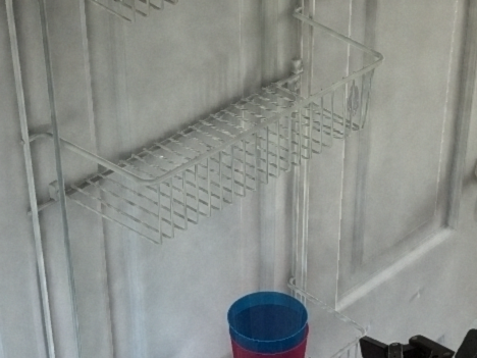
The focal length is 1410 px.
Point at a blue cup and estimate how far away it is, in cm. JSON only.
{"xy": [261, 321], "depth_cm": 139.5}
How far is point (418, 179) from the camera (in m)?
1.588
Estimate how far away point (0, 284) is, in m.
1.146
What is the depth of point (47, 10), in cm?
105.3
